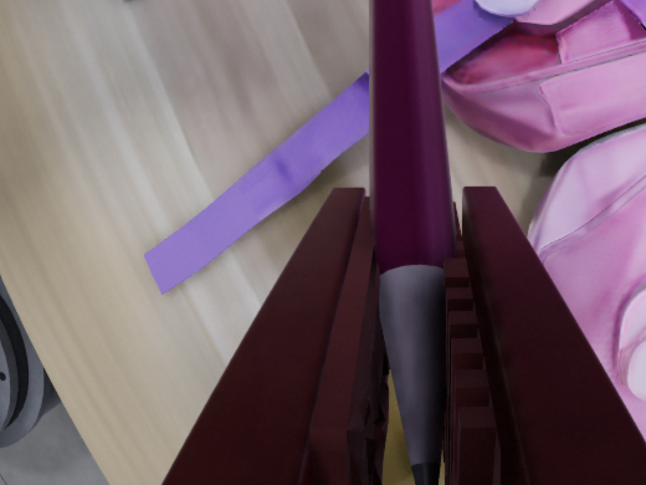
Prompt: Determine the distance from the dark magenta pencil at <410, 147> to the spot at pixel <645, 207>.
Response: About 26 centimeters apart.

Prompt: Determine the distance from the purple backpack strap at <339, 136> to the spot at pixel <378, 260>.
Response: About 26 centimeters apart.

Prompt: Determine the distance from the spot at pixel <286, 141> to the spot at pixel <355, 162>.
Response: About 4 centimeters apart.

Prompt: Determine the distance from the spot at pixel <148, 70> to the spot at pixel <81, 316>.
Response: About 15 centimeters apart.

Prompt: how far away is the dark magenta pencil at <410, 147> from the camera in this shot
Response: Depth: 6 centimeters.

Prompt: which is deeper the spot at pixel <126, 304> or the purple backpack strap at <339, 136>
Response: I think the spot at pixel <126, 304>.

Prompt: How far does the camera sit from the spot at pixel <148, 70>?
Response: I'd say 35 centimeters.

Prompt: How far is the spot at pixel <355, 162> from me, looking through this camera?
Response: Maybe 34 centimeters.

